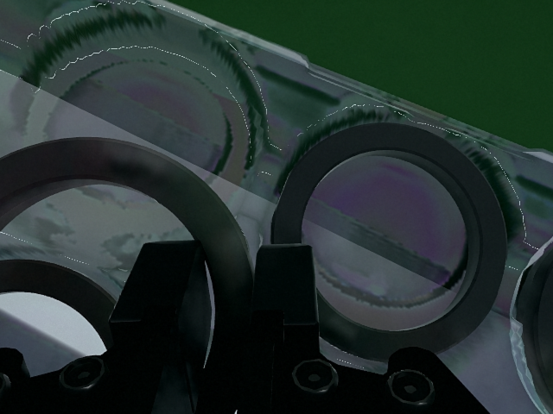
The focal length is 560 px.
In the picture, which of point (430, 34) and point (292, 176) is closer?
point (292, 176)

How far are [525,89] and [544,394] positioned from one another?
0.082 metres

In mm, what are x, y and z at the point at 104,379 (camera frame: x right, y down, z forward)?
(-18, 18, 59)

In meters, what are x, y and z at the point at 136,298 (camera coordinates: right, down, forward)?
(-0.018, 0.012, 0.072)

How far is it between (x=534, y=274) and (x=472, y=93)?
0.052 metres

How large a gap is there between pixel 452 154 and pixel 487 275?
3.0 centimetres

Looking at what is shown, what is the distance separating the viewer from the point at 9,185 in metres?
0.089

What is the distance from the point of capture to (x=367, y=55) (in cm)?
15.4

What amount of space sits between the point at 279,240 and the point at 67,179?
0.170 feet

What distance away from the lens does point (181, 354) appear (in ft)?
0.234

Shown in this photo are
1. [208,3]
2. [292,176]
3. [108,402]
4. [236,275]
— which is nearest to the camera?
[108,402]

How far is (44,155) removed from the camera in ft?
0.295

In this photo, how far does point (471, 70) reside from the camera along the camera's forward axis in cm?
15.5

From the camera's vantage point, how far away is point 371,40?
0.155 m

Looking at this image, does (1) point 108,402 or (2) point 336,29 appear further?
(2) point 336,29

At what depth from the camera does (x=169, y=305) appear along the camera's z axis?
0.229ft

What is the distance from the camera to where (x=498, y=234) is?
5.17 inches
